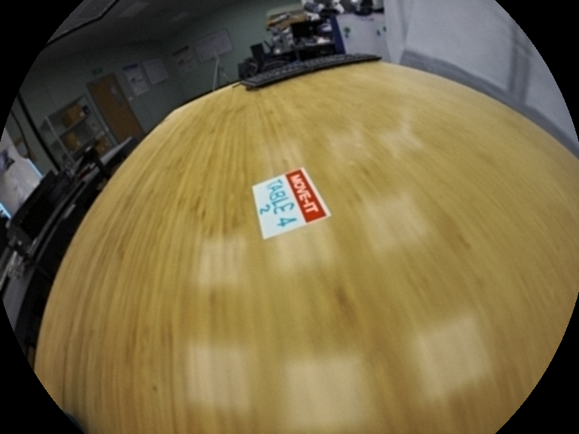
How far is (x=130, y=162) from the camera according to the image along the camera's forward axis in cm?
33.5

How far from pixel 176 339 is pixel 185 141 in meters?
0.291

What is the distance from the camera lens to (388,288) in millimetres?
75

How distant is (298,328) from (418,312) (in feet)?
0.159

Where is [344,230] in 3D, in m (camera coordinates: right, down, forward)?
(0.028, 0.007, 0.100)

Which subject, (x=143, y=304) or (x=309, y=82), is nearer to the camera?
(x=143, y=304)

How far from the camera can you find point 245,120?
0.859 ft

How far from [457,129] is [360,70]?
359 millimetres

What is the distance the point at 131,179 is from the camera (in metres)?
0.250

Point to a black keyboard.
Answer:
[249, 82]

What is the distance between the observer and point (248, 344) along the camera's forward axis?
7.3 centimetres

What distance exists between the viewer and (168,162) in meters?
0.238

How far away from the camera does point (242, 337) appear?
75 millimetres

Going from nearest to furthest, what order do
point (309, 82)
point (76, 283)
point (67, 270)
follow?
point (76, 283), point (67, 270), point (309, 82)

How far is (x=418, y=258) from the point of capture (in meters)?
0.079

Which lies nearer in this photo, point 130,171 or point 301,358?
point 301,358

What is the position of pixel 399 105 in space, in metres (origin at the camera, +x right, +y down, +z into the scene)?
(0.130, -0.132, 0.195)

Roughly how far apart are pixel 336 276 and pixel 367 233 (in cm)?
2.7
